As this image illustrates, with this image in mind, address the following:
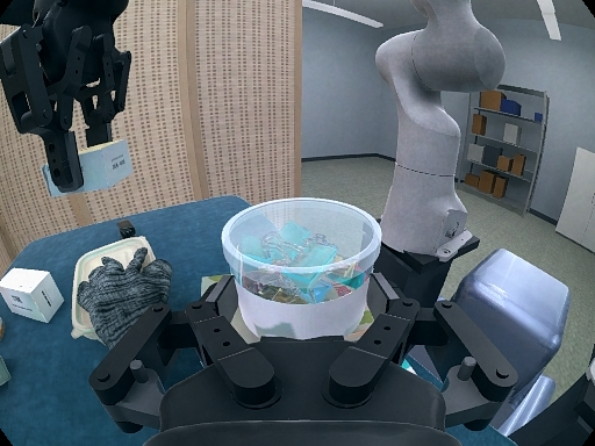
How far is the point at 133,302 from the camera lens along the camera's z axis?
195mm

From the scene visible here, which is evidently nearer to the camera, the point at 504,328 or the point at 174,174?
the point at 504,328

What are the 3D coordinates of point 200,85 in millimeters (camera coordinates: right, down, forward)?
(-383, -544, 830)

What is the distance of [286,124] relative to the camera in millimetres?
1063

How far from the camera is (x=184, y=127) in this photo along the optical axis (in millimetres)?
861

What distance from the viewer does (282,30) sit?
33.93 inches

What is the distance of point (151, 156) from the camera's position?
32.57 inches

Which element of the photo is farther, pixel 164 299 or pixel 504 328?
pixel 504 328

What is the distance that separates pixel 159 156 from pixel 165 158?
26mm

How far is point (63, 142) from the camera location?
96 millimetres

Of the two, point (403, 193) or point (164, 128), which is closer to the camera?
point (403, 193)

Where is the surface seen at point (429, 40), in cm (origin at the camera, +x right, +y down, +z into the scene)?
(19.0, -26.3, 25.5)

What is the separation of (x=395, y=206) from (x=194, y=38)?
3.127ft

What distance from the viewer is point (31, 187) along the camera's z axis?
0.57 metres

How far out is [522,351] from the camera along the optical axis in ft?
0.71

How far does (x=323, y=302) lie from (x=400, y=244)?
1.062ft

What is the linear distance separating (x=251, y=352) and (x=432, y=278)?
1.506 ft
